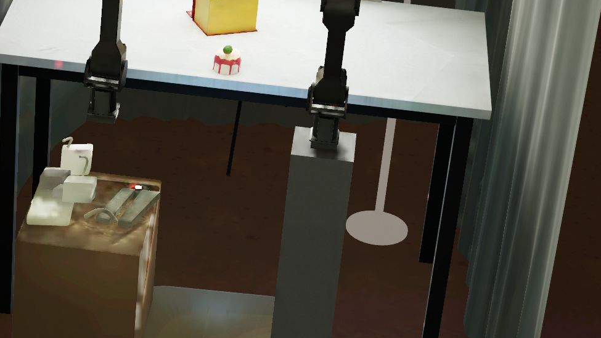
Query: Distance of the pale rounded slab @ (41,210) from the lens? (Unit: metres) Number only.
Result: 4.1
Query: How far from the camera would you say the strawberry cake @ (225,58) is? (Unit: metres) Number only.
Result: 4.4
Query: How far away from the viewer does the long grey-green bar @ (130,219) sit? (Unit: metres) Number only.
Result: 4.1
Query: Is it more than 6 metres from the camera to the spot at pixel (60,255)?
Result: no
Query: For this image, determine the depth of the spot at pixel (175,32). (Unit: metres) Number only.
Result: 4.6
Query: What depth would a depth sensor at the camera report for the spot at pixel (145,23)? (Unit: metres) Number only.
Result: 4.6
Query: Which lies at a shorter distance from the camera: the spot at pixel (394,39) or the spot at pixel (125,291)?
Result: spot at pixel (125,291)
